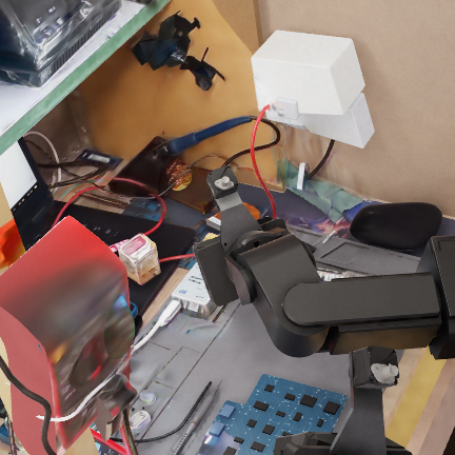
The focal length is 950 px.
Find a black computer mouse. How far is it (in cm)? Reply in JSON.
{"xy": [373, 225], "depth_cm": 119.5}
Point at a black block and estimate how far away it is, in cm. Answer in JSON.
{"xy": [137, 177], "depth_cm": 129.8}
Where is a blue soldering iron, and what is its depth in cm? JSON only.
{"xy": [182, 141], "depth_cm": 124.9}
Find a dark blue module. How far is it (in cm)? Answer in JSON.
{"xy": [101, 157], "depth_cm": 139.0}
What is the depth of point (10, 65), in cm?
98.4
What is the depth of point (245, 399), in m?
1.035
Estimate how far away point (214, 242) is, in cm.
101.6
